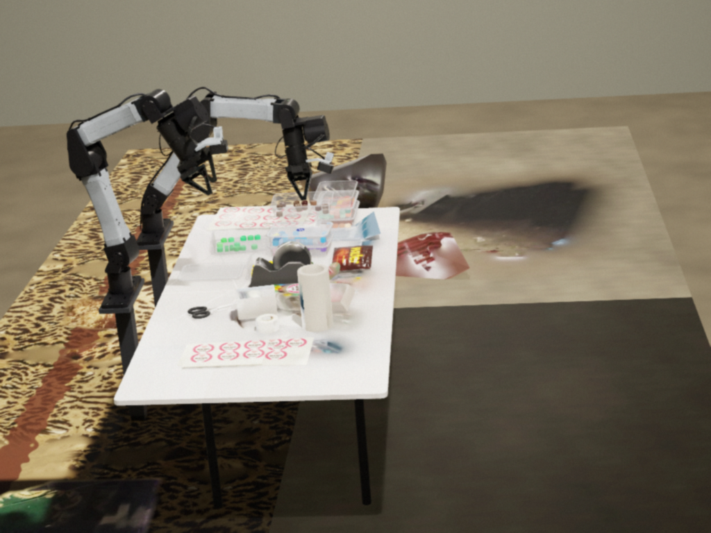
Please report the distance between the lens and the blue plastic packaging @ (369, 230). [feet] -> 13.3 feet
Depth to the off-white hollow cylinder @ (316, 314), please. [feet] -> 11.4 feet
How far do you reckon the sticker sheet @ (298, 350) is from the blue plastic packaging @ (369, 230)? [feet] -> 2.5 feet
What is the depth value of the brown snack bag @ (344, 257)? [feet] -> 12.8 feet
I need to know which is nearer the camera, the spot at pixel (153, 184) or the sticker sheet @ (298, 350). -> the sticker sheet @ (298, 350)
